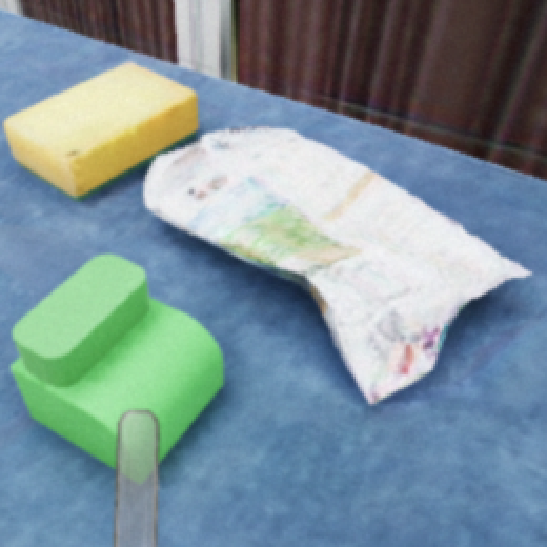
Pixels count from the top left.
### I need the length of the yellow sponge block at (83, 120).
Around 0.116 metres long.

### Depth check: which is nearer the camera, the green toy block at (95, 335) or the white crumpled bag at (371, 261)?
Pretty sure it's the green toy block.

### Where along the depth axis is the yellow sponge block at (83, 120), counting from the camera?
The yellow sponge block at (83, 120) sits about 0.381 metres away.

